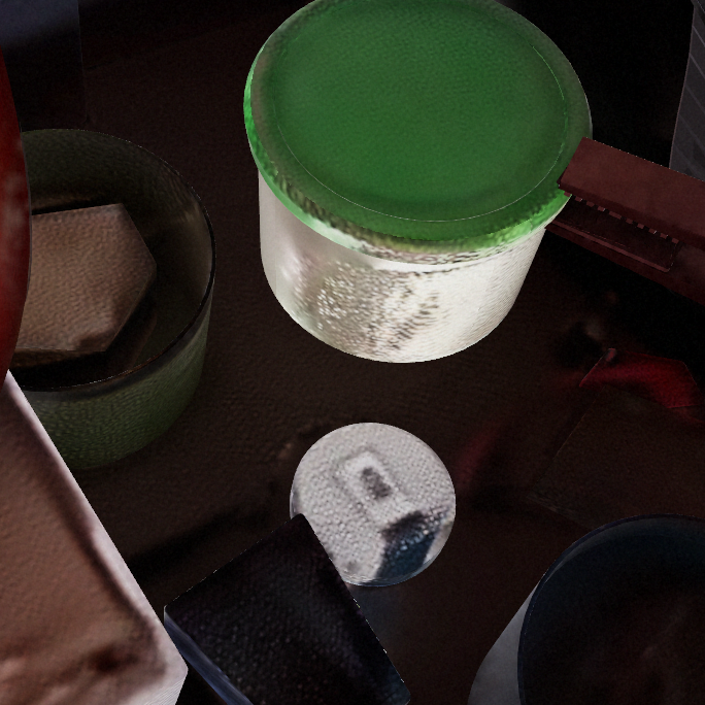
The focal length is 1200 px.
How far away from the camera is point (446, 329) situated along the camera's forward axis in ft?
1.442

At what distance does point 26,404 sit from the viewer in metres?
0.304

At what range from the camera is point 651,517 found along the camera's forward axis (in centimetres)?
39.7

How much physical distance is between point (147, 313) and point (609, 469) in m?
0.198

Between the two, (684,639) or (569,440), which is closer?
(684,639)

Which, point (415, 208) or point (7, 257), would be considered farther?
point (415, 208)

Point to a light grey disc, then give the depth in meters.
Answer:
[376, 526], 0.462 meters

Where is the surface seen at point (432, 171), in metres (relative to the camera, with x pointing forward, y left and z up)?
(0.395, -0.026, 0.060)

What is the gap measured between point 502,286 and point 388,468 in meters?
0.091

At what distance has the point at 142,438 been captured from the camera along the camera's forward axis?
0.470 metres

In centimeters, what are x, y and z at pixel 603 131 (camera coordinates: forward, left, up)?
(47.4, -10.0, 8.8)

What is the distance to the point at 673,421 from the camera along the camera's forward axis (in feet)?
1.673

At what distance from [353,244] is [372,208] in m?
0.013

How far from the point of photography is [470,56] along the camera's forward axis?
16.63 inches

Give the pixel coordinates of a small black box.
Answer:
(288,595)

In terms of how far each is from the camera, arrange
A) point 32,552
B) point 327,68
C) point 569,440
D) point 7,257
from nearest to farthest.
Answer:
point 7,257
point 32,552
point 327,68
point 569,440

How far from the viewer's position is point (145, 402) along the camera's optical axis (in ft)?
1.452

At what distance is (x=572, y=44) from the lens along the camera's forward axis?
1.529ft

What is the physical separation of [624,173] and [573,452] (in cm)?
14.7
